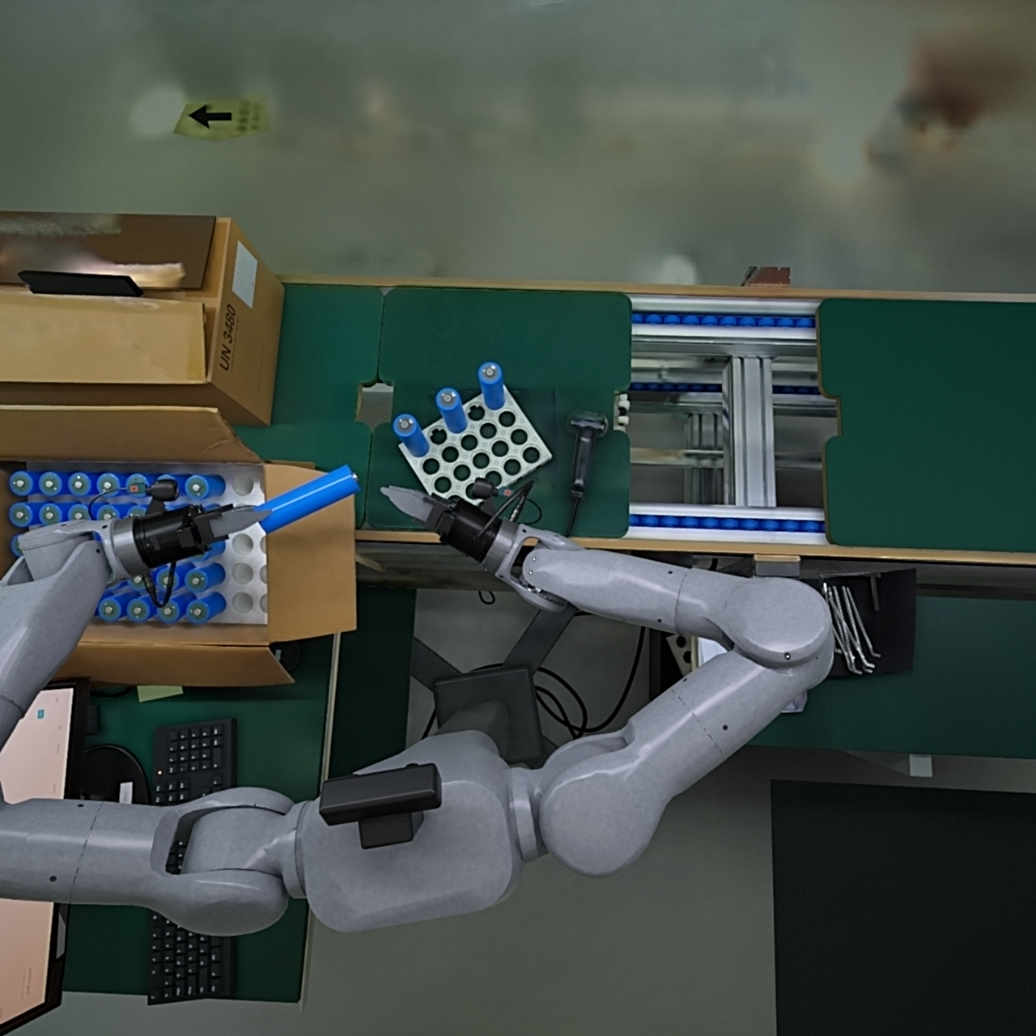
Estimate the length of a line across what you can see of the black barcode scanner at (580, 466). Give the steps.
Real size ~ 15.6 cm
Edges: (575, 497), (589, 412)
Size in the image = sqrt((589 - 575)**2 + (497 - 412)**2) = 86 px
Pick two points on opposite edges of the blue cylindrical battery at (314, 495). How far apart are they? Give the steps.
Real size ~ 14.0 cm
Edges: (258, 522), (356, 476)
Size in the image = sqrt((356 - 258)**2 + (522 - 476)**2) = 108 px
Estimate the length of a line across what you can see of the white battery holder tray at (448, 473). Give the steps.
Real size ~ 23.2 cm
Edges: (423, 484), (527, 419)
Size in the image = sqrt((527 - 423)**2 + (484 - 419)**2) = 123 px
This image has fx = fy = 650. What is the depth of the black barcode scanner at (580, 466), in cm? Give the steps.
Depth = focal length * real size / size in the image = 650 * 15.6 / 86 = 117.9 cm
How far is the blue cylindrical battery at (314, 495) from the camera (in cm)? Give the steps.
Depth = focal length * real size / size in the image = 650 * 14.0 / 108 = 84.3 cm
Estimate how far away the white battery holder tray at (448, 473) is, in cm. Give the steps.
Depth = focal length * real size / size in the image = 650 * 23.2 / 123 = 122.6 cm
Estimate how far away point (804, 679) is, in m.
0.692
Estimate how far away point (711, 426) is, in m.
1.739
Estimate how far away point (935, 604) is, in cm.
122.9
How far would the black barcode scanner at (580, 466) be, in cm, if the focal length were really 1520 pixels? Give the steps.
Depth = focal length * real size / size in the image = 1520 * 15.6 / 86 = 275.7 cm
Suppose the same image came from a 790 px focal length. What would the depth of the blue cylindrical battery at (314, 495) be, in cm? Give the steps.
Depth = focal length * real size / size in the image = 790 * 14.0 / 108 = 102.4 cm
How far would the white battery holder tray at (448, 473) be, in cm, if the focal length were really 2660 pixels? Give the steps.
Depth = focal length * real size / size in the image = 2660 * 23.2 / 123 = 501.7 cm
